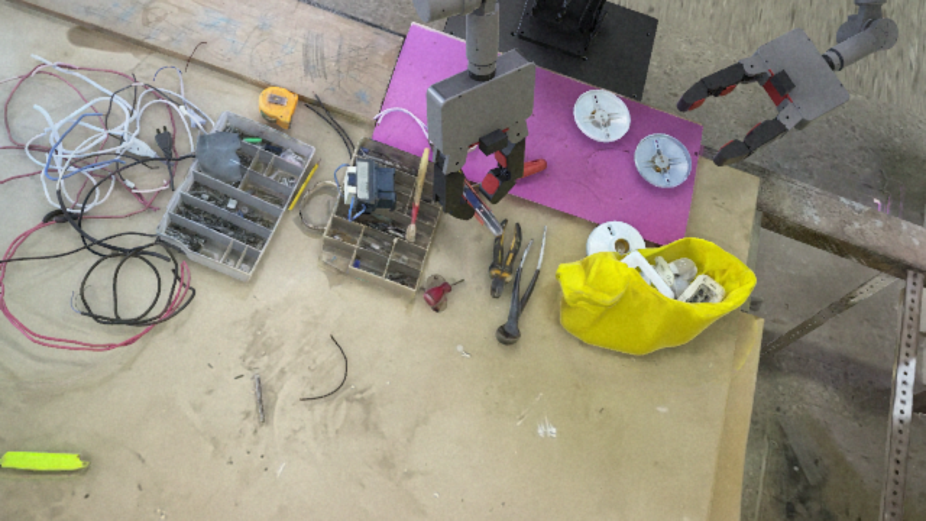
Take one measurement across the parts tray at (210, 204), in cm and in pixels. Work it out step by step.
Physical size ≈ 17.6 cm
Opposite edges: (188, 170), (280, 217)
Size in the image = √((280 − 188)² + (217 − 170)²) = 103 px
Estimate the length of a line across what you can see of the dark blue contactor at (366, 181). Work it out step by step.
Physical size ≈ 9.4 cm
Opposite edges: (360, 157), (374, 210)
Size in the image = √((374 − 360)² + (210 − 157)²) = 55 px
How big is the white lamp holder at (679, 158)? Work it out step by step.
Physical size ≈ 11.4 cm
Opposite edges: (635, 160), (691, 160)
Size in the image = 691 − 635 = 56 px
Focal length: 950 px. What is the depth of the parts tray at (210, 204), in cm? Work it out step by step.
Depth = focal length × physical size / size in the image = 950 × 17.6 / 103 = 162.3 cm
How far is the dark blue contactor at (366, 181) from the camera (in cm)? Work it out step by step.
Depth = focal length × physical size / size in the image = 950 × 9.4 / 55 = 162.4 cm
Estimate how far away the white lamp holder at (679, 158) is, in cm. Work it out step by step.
Depth = focal length × physical size / size in the image = 950 × 11.4 / 56 = 193.4 cm
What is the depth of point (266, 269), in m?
1.650
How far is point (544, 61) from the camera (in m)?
2.325
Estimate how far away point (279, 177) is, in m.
1.719
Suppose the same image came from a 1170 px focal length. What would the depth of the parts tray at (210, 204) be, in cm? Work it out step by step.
Depth = focal length × physical size / size in the image = 1170 × 17.6 / 103 = 199.9 cm
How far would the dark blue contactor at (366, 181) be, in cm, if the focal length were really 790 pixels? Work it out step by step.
Depth = focal length × physical size / size in the image = 790 × 9.4 / 55 = 135.0 cm
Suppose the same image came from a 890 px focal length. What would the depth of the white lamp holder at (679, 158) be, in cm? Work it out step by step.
Depth = focal length × physical size / size in the image = 890 × 11.4 / 56 = 181.2 cm
